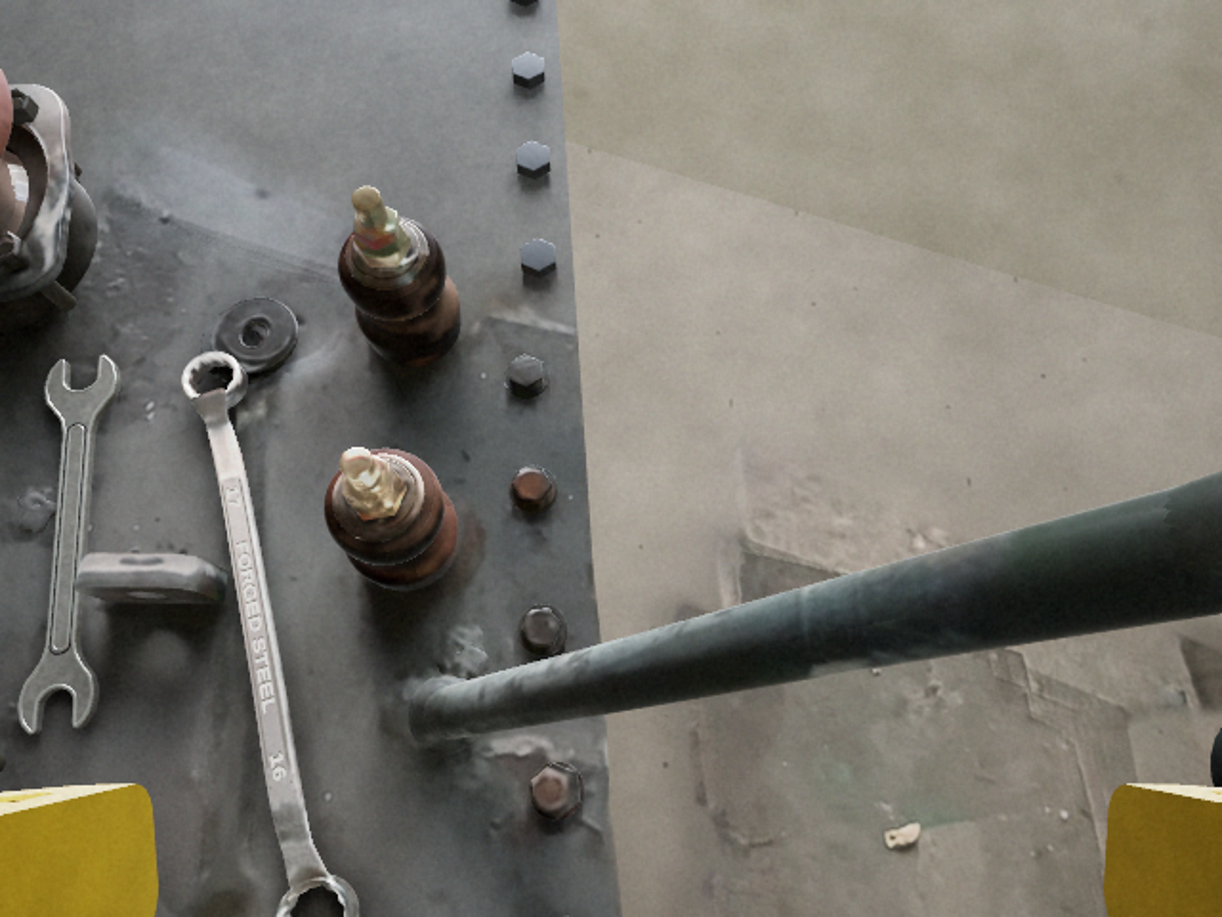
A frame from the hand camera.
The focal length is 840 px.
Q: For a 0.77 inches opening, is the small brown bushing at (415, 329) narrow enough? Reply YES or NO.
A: NO
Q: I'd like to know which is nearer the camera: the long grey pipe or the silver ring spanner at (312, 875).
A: the long grey pipe
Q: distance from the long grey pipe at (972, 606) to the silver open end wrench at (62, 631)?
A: 15.0 inches
